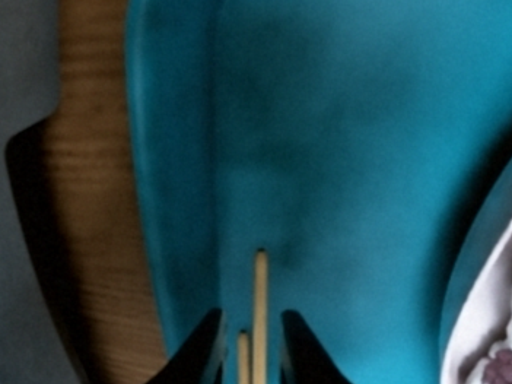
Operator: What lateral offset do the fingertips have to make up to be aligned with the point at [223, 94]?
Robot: Left by 0.7 centimetres
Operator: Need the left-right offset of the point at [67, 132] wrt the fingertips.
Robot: Left by 5.9 centimetres
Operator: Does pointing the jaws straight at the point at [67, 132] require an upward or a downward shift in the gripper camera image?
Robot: Up
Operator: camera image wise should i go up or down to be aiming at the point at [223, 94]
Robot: Up
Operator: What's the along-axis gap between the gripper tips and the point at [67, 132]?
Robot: 2.9 centimetres
